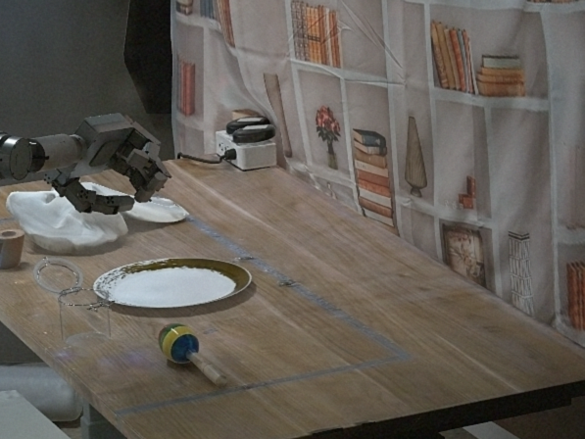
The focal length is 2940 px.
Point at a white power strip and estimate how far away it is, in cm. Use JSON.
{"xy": [229, 154], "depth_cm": 555.9}
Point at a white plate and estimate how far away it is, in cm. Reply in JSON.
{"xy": [192, 280], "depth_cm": 492.0}
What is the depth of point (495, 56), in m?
4.68
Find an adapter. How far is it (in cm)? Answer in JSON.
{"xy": [242, 135], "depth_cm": 554.1}
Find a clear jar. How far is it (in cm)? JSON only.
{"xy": [76, 322], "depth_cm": 462.0}
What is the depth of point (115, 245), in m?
5.15
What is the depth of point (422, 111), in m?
4.95
